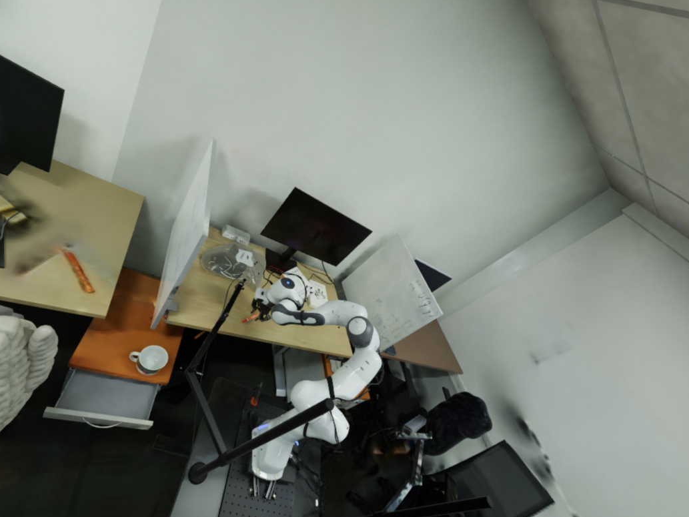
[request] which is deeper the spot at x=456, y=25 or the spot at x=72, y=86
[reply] The spot at x=456, y=25.
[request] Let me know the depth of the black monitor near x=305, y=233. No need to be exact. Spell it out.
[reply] One hundred seventy-seven centimetres.
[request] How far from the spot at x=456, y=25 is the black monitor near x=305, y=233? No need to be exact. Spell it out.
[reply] One hundred twenty centimetres.
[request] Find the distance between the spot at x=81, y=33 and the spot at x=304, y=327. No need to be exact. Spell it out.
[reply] One hundred sixty-six centimetres.
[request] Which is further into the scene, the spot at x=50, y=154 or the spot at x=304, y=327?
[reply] The spot at x=304, y=327.
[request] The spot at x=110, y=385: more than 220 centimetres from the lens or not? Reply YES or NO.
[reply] NO.
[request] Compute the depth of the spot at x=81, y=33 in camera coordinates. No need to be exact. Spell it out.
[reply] One hundred eight centimetres.
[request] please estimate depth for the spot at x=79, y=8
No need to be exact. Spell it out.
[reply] One hundred four centimetres.
